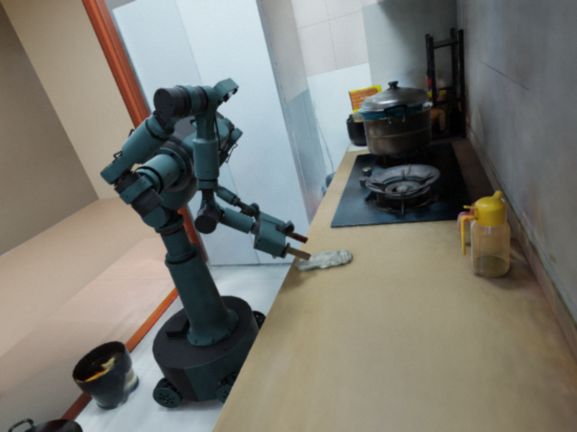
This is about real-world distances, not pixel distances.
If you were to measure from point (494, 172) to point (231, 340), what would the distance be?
123.6 cm

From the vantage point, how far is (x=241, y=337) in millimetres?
1584

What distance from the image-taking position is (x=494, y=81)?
1.05 metres

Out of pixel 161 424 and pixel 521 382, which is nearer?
pixel 521 382

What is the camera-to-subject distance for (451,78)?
75.05 inches

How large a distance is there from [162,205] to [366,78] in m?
1.70

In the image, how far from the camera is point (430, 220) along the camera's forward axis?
3.544 feet

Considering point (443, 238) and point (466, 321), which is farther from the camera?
point (443, 238)

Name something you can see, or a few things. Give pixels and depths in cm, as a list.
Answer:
- black rubbish bin [108,367]: 176.1 cm
- crumpled cloth [315,259]: 100.9 cm
- clear oil jug [496,237]: 76.2 cm
- steel steamer pot [383,136]: 143.6 cm
- domed metal cover [415,94]: 137.4 cm
- grey burner ring [412,170]: 129.1 cm

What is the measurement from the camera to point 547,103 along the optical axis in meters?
0.64

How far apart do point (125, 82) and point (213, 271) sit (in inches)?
55.70

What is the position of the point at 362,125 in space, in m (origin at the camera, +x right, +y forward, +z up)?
(0.389, 1.868, 0.476)

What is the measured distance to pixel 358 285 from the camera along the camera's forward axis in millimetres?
892

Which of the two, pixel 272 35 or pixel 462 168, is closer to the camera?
pixel 462 168

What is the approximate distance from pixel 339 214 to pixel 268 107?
3.334 ft

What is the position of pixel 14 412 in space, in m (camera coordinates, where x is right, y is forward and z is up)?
(-1.441, 1.868, -1.038)

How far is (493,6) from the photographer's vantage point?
99.6 cm

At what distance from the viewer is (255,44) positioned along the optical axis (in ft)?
6.13
